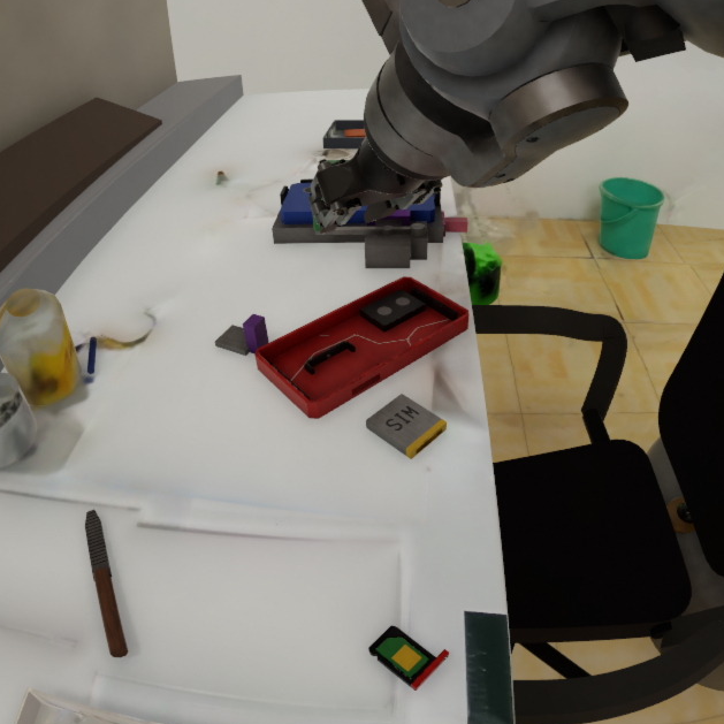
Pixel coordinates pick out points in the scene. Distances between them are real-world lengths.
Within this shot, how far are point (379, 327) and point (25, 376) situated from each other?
0.995ft

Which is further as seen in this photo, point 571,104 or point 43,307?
point 43,307

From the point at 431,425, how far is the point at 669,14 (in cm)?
30.0

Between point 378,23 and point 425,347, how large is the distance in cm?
25.9

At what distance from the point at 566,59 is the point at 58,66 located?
0.86 meters

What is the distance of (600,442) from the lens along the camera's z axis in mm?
829

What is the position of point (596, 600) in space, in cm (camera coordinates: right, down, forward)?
(29.4, 30.2, 62.9)

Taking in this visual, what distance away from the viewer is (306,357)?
1.534 ft

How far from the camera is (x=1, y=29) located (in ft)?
1.87

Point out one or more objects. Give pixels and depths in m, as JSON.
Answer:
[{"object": "red phone case", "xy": [386, 318], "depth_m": 0.493}, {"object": "bottle", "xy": [42, 374], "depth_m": 0.409}, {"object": "green bucket", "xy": [618, 225], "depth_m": 1.889}]

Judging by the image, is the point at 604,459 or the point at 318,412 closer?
the point at 318,412

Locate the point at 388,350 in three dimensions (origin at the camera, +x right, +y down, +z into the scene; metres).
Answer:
(0.022, -0.010, 0.470)

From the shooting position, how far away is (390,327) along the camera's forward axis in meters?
0.49

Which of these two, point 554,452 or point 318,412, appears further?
point 554,452

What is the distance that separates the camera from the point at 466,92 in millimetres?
203

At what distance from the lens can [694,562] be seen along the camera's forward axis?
2.485 feet

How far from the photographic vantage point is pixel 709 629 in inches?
18.37

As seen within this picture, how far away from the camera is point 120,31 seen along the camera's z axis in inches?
35.22
